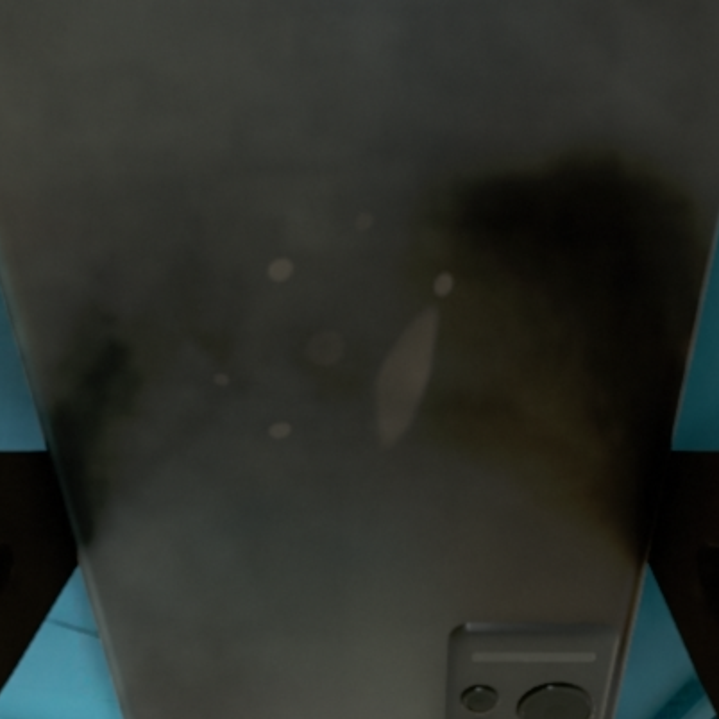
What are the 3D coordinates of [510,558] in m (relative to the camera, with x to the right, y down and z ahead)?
(0.020, 0.026, 0.074)

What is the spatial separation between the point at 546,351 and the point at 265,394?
0.106 ft

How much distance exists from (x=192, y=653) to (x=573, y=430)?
2.50 inches

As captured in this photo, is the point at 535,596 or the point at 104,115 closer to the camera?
the point at 104,115

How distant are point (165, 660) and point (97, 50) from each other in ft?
0.265

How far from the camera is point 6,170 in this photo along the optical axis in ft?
0.185

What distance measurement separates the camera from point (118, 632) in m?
0.086

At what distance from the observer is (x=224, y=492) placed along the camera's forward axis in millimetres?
73

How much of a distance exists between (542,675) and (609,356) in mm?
51

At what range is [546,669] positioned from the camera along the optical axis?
0.082m

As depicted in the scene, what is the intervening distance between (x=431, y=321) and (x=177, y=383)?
3.0 centimetres

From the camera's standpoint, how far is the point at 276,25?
0.157 feet

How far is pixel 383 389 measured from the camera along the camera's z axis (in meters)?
0.064

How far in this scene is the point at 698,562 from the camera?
62mm

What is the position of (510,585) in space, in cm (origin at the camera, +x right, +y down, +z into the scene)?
(2.1, 3.0, 7.7)

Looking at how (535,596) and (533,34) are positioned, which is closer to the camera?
(533,34)

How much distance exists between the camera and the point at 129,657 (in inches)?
3.47

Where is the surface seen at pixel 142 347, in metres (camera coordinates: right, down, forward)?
(-0.024, -0.002, 0.064)

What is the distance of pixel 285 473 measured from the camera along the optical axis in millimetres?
71

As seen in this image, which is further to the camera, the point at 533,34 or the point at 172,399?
the point at 172,399

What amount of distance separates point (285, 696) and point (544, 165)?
84 millimetres
